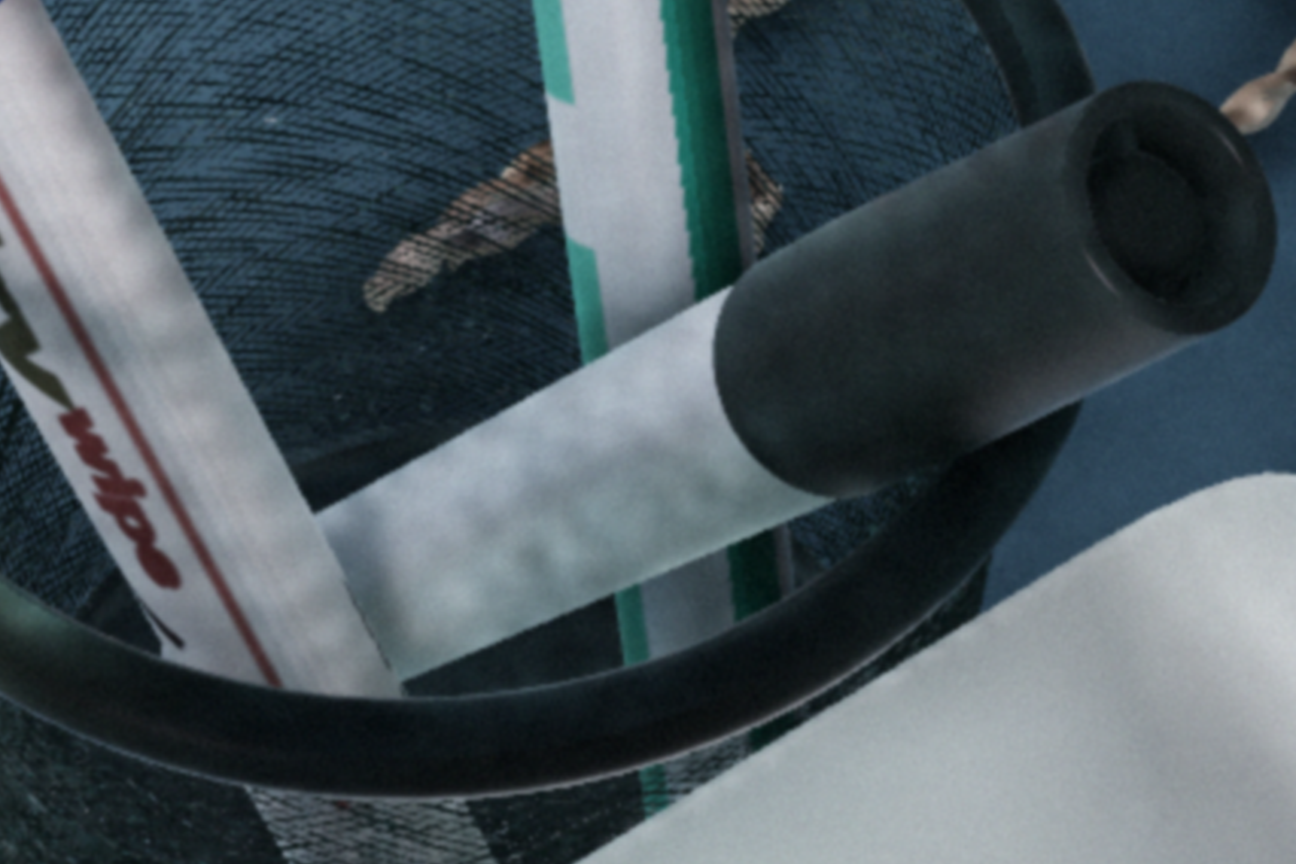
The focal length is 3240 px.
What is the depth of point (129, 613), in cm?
29.3
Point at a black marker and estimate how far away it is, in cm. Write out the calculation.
Pixel: (448, 552)
Opposite edges: (522, 401), (615, 592)
Size in the image = √((615 - 522)² + (592 - 401)²) = 212 px
True size ≈ 1.5 cm
Depth = focal length × true size / size in the image = 3240 × 1.5 / 212 = 22.9 cm
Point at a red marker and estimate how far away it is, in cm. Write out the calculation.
Pixel: (613, 153)
Opposite edges: (550, 128), (739, 102)
Size in the image = √((739 - 550)² + (128 - 102)²) = 191 px
True size ≈ 1.4 cm
Depth = focal length × true size / size in the image = 3240 × 1.4 / 191 = 23.7 cm
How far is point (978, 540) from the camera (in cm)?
19.2
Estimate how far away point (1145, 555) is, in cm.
14.6
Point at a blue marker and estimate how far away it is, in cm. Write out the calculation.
Pixel: (211, 488)
Opposite edges: (39, 428), (215, 334)
Size in the image = √((215 - 39)² + (428 - 334)²) = 200 px
True size ≈ 1.4 cm
Depth = focal length × true size / size in the image = 3240 × 1.4 / 200 = 22.7 cm
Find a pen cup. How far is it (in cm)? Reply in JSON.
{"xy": [187, 749], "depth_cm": 18.2}
